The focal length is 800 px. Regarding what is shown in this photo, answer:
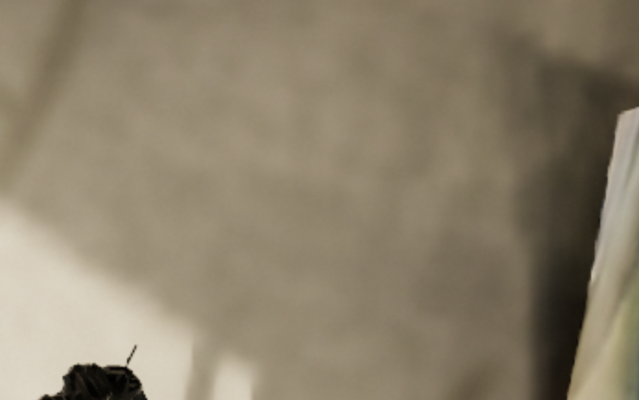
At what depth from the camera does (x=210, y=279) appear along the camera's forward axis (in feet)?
0.584

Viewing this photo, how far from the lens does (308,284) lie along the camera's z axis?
17.2 cm

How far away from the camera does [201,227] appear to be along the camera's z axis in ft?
0.574

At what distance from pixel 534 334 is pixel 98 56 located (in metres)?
0.105

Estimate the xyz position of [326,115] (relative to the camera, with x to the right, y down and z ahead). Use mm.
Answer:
(2, -17, 160)

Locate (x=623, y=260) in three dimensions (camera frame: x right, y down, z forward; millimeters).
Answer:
(58, 12, 146)

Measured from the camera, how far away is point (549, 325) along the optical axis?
15.9 cm

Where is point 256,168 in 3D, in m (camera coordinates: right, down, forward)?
(-0.012, -0.006, 0.167)

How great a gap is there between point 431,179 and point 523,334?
3.8 cm

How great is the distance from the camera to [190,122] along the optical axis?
16.9 centimetres

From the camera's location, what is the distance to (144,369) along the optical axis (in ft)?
0.623

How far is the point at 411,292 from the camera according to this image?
0.166m

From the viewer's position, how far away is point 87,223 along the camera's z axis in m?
0.183

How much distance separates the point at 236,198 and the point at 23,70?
0.166 ft

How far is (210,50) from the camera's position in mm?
163
